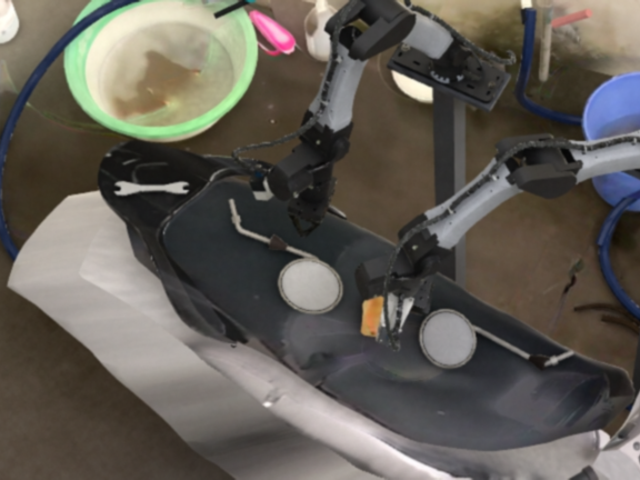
The white bottle at column 0, row 18 or the round side mirror at column 318, row 293, which one's closer?
1. the white bottle
2. the round side mirror
2
The blue water hose at column 20, row 98 or the spot at pixel column 322, row 279, which one's closer?
1. the spot at pixel column 322, row 279
2. the blue water hose at column 20, row 98
1
The light grey wrench at column 175, row 188 or the pink brush at column 272, row 30, which one's closer?
1. the light grey wrench
2. the pink brush
1
The spot at pixel column 468, row 395 or the spot at pixel column 553, row 119, which one's closer?
1. the spot at pixel column 468, row 395
2. the spot at pixel column 553, row 119
1
